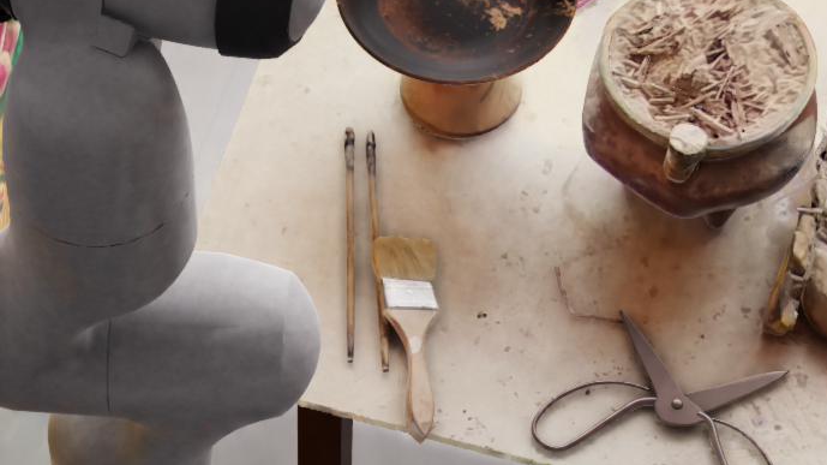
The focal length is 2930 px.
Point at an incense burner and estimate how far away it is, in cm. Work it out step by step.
Location: (661, 118)
Opposite edges: (602, 168), (805, 23)
Size in the image = sqrt((805 - 602)^2 + (168 - 23)^2) = 249 px
Actual size ≈ 19.2 cm
Depth = focal length * actual size / size in the image = 2930 * 19.2 / 249 = 225.9 cm
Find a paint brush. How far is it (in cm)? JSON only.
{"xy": [414, 267], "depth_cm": 229.4}
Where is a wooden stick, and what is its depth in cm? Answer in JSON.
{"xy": [372, 191], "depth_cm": 233.8}
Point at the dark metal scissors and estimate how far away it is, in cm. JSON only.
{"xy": [667, 393], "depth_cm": 224.4}
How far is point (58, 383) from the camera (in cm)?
182.8
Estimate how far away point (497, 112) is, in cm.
237.7
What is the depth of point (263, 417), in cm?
186.4
